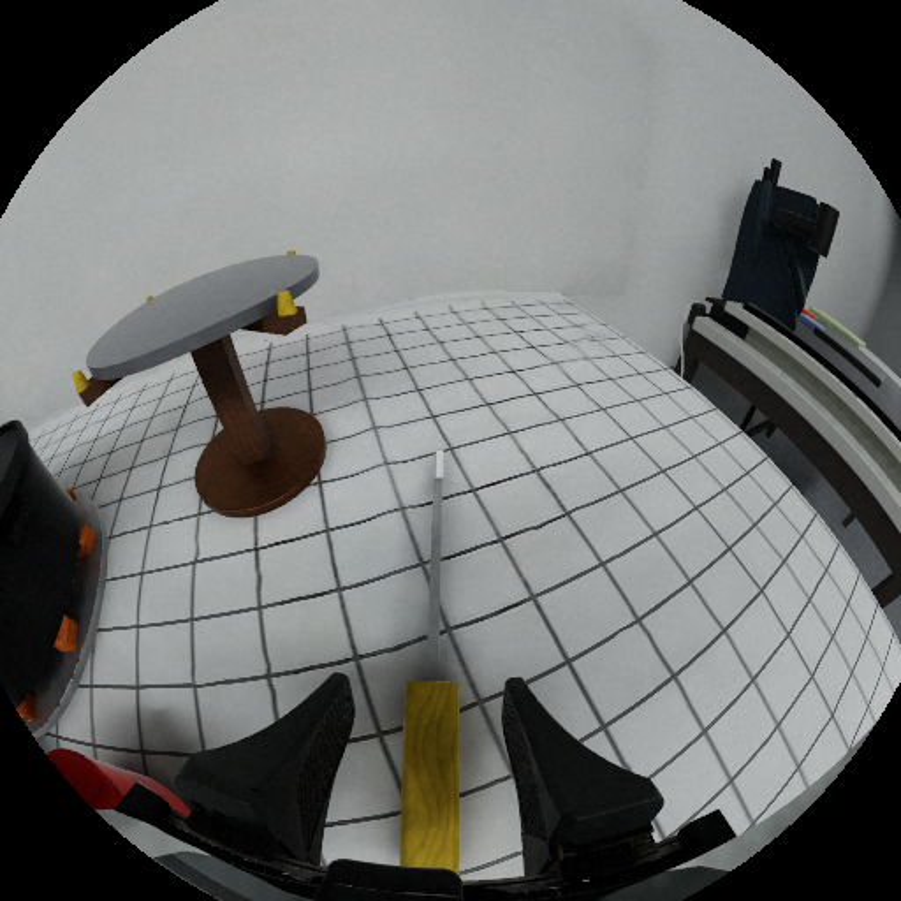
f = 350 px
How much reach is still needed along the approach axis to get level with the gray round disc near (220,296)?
4.4 centimeters along the approach axis.
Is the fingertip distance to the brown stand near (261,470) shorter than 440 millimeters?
Yes.
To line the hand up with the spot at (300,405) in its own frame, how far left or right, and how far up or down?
Aligning the claw with the spot at (300,405) in the gripper frame takes 12.4 centimeters to the left and 11.5 centimeters up.
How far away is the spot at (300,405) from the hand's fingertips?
Looks like 25.4 centimeters.
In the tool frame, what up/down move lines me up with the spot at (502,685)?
The up/down move of the end effector in its own frame that lines it up with the spot at (502,685) is 2.2 centimeters down.
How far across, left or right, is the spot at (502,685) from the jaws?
Just about 3.2 centimeters to the right.
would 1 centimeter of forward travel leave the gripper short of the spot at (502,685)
Yes.
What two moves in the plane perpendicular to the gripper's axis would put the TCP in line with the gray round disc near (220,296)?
The gripper should go 10.8 centimeters to the left and 16.4 centimeters up.
